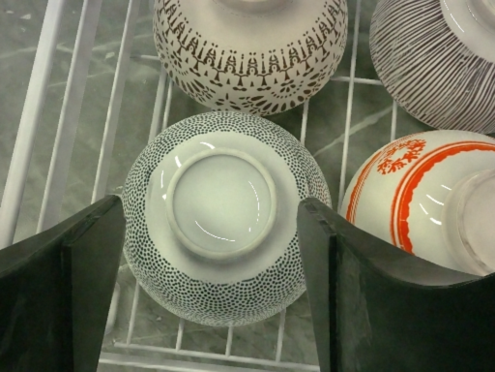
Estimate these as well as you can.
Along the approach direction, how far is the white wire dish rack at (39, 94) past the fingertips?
0.027 m.
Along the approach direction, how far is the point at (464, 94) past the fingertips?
0.079 m.
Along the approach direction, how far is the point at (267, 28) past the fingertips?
0.097 m.
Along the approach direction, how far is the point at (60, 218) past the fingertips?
0.067 m.
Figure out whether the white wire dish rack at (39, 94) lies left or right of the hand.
Left.
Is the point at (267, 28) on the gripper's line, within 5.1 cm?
Yes.
